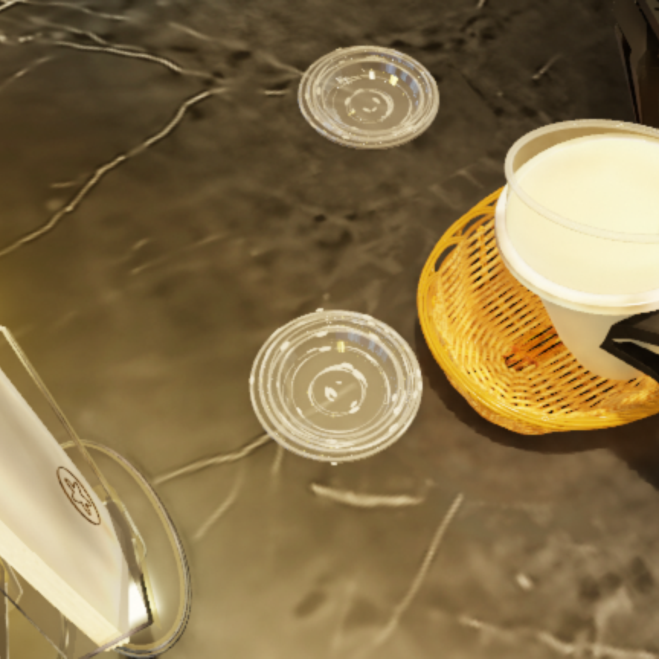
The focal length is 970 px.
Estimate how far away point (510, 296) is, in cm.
56.5
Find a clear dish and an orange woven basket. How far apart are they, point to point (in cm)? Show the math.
Clear dish: pixel (357, 406), depth ≈ 52.3 cm
Orange woven basket: pixel (441, 340), depth ≈ 50.8 cm
Difference across the image ≈ 5.7 cm
Depth difference = 52.3 - 50.8 = 1.5 cm
Total distance = sqrt(difference across the image^2 + depth difference^2) = sqrt(5.7^2 + 1.5^2) = 5.9 cm
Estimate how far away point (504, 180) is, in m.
0.621
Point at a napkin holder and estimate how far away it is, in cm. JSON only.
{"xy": [113, 482], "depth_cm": 49.1}
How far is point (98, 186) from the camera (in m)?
0.599
